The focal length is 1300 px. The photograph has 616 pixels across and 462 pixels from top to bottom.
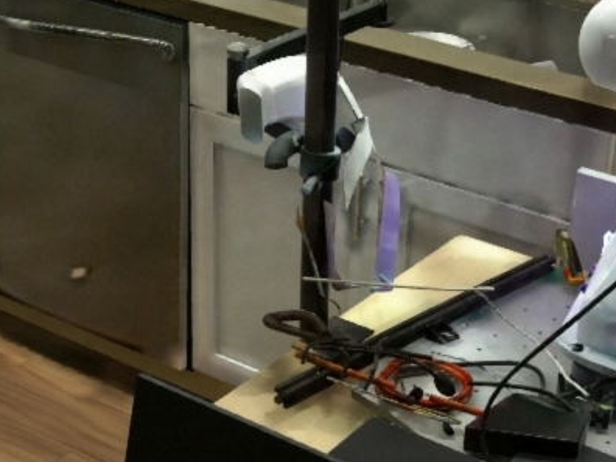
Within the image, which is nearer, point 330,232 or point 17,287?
point 330,232

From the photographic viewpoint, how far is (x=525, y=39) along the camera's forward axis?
2.551 meters

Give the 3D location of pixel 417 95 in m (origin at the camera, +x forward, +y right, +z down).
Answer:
(2.172, 0.184, -0.227)

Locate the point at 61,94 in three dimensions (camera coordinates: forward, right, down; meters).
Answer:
(2.666, -0.497, -0.277)

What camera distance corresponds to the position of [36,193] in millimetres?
2817

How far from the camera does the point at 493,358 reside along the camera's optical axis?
1509 millimetres

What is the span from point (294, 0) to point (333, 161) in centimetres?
117.2

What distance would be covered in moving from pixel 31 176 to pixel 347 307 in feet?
2.621

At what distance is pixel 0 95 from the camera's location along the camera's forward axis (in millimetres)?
2772

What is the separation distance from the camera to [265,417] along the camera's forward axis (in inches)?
55.52

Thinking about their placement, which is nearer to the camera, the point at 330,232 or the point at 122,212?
the point at 330,232

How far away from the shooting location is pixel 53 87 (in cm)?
267.2

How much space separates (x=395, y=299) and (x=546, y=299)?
19.2cm

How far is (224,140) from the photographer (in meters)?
2.462

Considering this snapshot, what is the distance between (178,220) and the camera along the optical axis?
260.3cm

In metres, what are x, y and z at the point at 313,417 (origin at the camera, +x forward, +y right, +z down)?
(1.412, 0.006, 0.202)

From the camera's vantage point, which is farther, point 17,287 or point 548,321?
point 17,287

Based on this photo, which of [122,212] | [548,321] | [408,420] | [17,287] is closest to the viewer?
[408,420]

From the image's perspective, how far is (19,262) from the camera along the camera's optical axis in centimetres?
293.0

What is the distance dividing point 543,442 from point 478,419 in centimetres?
7.1

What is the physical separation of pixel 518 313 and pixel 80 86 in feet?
4.291

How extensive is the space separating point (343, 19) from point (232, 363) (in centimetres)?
111.6

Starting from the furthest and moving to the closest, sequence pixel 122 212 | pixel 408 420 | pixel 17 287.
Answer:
1. pixel 17 287
2. pixel 122 212
3. pixel 408 420
